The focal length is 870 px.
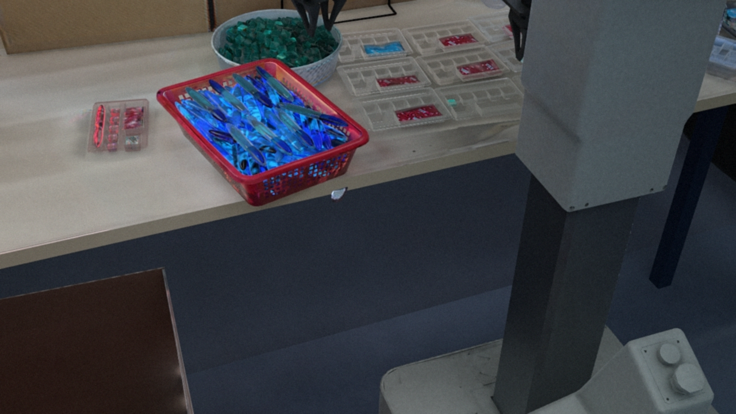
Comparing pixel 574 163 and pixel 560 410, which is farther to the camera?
pixel 560 410

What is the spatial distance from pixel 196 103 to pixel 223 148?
0.363ft

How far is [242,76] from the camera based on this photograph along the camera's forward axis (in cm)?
147.8

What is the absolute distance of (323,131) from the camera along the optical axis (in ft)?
4.396

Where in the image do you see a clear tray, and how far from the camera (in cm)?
[362, 84], 157.0 cm

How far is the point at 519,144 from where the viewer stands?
1.272 metres

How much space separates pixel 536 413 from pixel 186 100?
29.28 inches

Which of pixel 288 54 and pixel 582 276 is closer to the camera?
pixel 582 276

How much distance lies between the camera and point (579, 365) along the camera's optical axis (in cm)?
144.8

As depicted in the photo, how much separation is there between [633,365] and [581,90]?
0.383 meters

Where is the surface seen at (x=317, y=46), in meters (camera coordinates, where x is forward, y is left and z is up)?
(1.595, 0.092, 0.295)

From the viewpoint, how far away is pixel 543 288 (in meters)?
1.337

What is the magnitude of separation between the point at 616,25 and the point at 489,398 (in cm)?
83.7

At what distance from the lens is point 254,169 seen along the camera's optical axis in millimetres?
1260

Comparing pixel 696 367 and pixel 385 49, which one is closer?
pixel 696 367

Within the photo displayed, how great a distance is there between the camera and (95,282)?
1.318 meters

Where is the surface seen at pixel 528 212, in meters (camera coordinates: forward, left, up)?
(1.334, -0.247, -0.008)

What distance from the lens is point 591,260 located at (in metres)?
1.292
